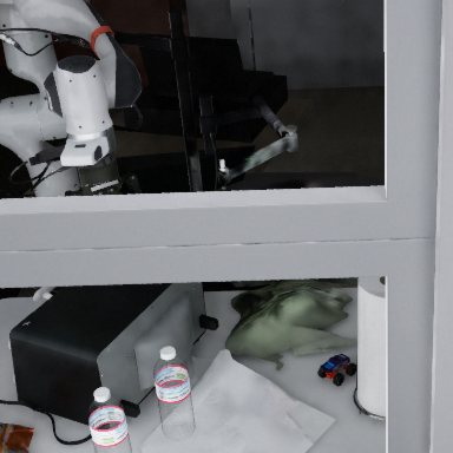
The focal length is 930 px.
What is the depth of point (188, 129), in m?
2.298
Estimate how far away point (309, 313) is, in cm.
200.5
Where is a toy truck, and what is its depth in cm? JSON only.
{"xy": [340, 360], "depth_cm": 186.0}
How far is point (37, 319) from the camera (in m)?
1.758
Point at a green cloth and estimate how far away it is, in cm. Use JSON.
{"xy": [304, 312], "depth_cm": 200.0}
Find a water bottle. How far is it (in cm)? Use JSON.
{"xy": [181, 419], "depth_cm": 171.3}
